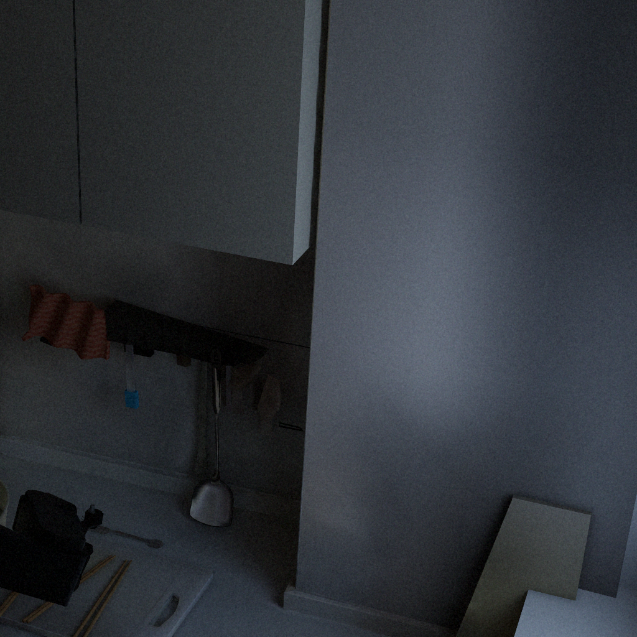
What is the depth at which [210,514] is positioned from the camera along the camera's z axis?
255.9cm

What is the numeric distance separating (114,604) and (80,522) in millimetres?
180

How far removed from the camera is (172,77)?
1924 millimetres

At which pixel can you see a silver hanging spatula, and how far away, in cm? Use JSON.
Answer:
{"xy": [216, 496], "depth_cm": 255.7}

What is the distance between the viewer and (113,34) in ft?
6.321

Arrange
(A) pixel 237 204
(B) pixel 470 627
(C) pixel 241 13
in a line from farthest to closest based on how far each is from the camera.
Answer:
(B) pixel 470 627, (A) pixel 237 204, (C) pixel 241 13

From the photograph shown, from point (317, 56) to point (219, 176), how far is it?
240 millimetres

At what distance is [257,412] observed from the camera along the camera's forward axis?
8.053 feet

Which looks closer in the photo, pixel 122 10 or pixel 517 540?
pixel 122 10

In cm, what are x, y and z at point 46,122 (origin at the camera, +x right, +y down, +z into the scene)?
(-43.9, -31.5, 203.0)

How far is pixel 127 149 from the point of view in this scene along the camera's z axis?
6.565 ft

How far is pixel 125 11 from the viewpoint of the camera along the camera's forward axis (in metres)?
1.904

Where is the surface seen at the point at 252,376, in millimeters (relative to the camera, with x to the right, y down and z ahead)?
(-127, 111, 2435)

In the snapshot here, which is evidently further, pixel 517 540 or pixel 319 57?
pixel 517 540

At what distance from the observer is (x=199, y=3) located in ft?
6.102

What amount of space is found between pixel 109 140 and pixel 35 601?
2.871ft

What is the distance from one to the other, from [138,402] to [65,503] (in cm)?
37.8

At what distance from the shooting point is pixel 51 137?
6.688ft
